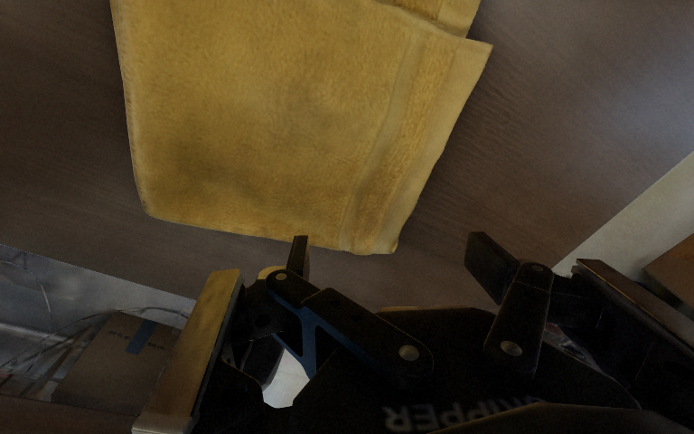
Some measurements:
depth of point 418,240
Tell me briefly. From the lens, point 418,240 is about 23.9 cm away.
Estimate the depth separation of point 307,136 relative to point 652,301. Tell me briefly. The front-to-back separation from point 652,301 back to point 307,136 is 8.0 cm.
Is point 443,51 nearer to the point the photo was taken from than point 653,287? (Y/N) Y.
Checking: how far is point 530,163 from my camera right now? Tell me briefly. The estimated depth of point 530,163 from the camera is 20.6 cm.
What's the camera depth reading for point 24,137? Tell me briefly. The camera sees point 24,137 at a depth of 18.0 cm.
How far is point 653,287 from point 24,137? Tell me briefly. The actual distance between point 653,287 and point 24,137 is close to 201.3 cm.
